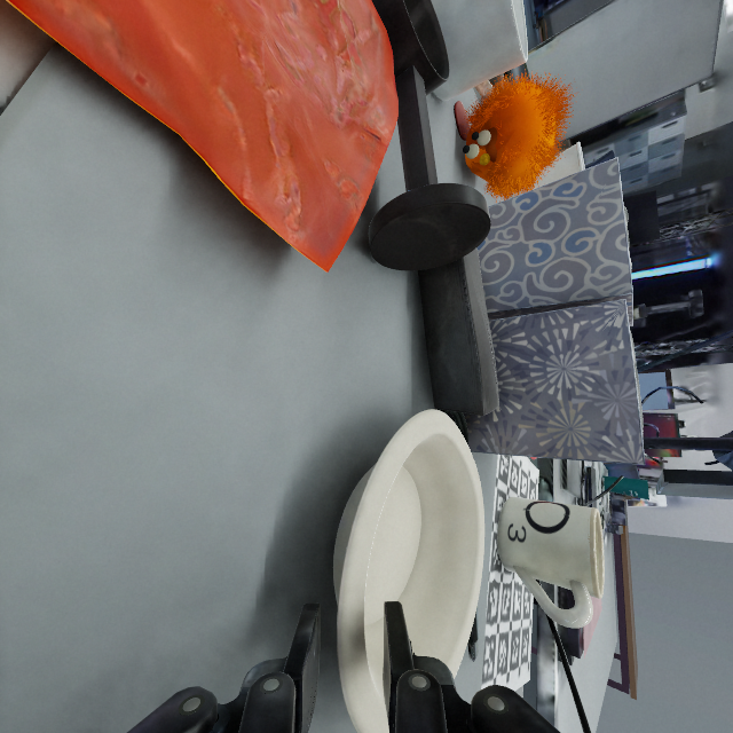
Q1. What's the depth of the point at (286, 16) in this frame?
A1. Roughly 138 millimetres

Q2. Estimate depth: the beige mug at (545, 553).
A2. Roughly 344 millimetres

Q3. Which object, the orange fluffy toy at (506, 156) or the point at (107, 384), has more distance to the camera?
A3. The orange fluffy toy at (506, 156)

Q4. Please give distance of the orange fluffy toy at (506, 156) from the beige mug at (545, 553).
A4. Roughly 399 millimetres

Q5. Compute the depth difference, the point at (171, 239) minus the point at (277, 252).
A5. Roughly -37 millimetres

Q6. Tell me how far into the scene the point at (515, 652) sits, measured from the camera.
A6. Roughly 403 millimetres

